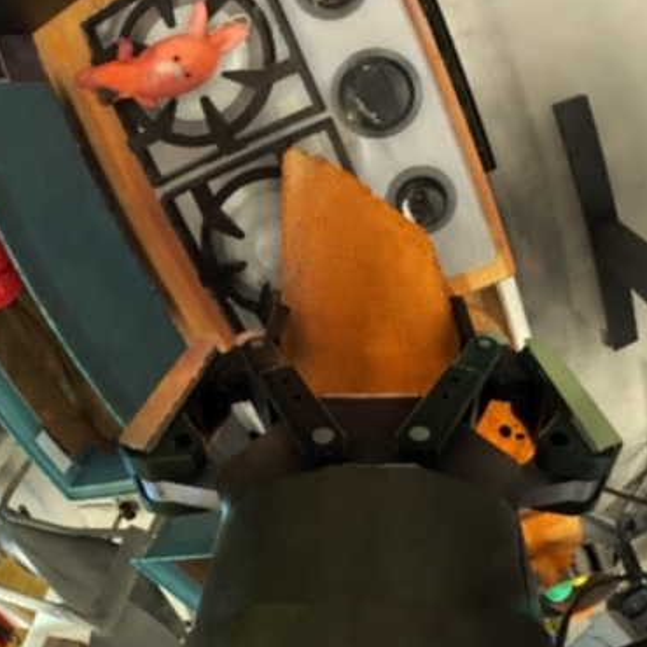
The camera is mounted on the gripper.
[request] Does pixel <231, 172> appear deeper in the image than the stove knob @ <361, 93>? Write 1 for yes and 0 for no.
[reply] 1
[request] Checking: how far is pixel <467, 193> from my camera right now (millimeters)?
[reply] 318 mm
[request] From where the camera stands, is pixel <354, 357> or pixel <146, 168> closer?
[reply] pixel <354, 357>
